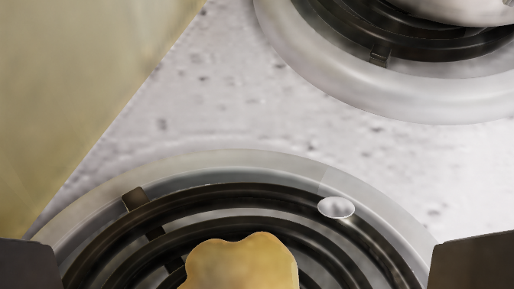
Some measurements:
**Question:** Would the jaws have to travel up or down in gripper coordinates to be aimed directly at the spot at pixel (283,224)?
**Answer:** down

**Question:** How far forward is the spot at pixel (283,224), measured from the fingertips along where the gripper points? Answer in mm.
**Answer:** 61

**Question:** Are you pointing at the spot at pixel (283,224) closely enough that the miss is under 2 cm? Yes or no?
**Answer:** No

